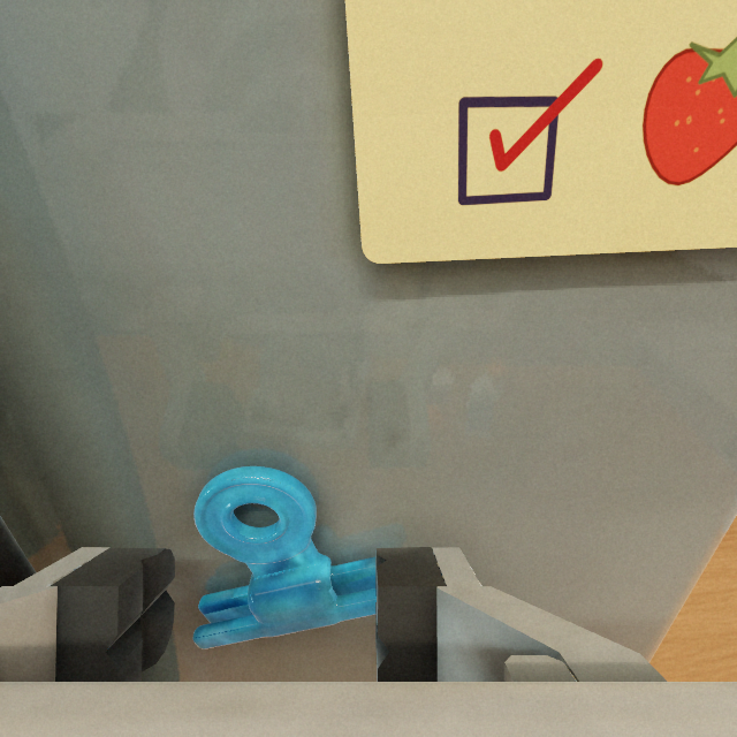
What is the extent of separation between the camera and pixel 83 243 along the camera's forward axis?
2.49 inches

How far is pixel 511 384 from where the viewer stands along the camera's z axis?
3.00 inches

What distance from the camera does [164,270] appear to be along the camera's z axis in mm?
65

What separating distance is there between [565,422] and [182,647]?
0.114 metres

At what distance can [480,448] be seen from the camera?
0.083 metres

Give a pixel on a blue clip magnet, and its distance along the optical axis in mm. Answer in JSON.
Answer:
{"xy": [285, 597], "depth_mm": 90}

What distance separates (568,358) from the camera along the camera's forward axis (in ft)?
0.244

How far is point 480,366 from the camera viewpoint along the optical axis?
0.244 feet

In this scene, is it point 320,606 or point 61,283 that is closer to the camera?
point 61,283

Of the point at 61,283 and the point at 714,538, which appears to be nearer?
the point at 61,283

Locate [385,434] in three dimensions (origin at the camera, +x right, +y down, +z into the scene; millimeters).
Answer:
(3, 12, 81)

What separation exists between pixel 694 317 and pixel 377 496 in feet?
0.215

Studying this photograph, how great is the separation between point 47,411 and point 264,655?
0.281 feet

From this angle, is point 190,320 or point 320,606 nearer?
point 190,320

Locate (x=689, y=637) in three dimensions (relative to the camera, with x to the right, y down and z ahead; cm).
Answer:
(31.3, 26.3, 42.1)

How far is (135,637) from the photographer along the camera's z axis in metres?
0.065

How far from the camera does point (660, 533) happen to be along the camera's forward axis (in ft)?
0.325
